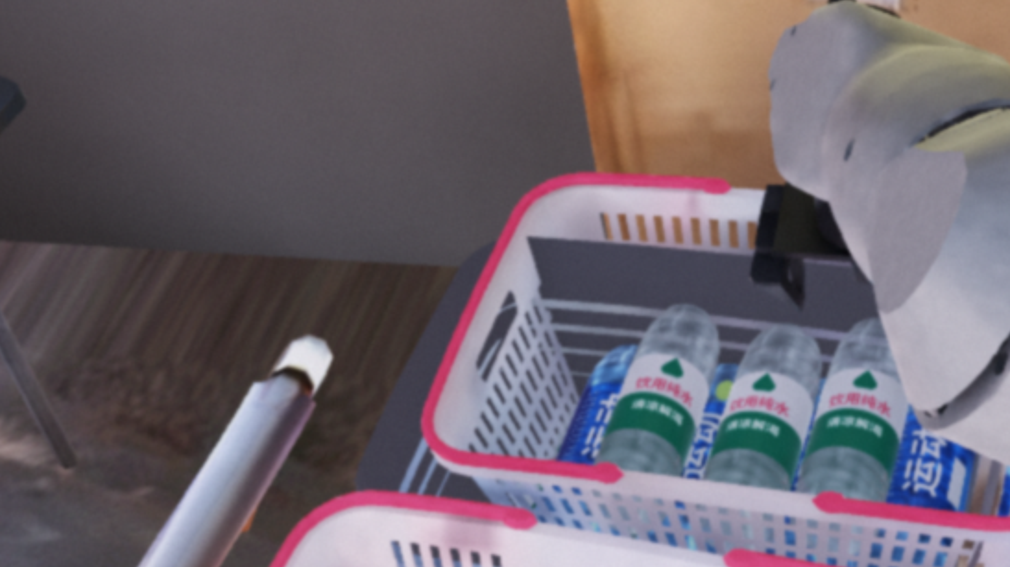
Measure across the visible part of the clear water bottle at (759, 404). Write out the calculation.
Physical span ≈ 6.1 cm
Endpoints: (729, 396), (810, 419)
Span in the image = √((810 - 729)² + (419 - 396)²) = 84 px
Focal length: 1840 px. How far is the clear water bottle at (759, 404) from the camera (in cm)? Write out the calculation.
Depth = focal length · physical span / span in the image = 1840 · 6.1 / 84 = 133.6 cm
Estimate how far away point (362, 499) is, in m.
1.198
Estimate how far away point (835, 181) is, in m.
0.779
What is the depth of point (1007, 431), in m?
0.591
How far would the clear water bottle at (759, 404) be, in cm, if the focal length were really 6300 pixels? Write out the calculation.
Depth = focal length · physical span / span in the image = 6300 · 6.1 / 84 = 457.5 cm
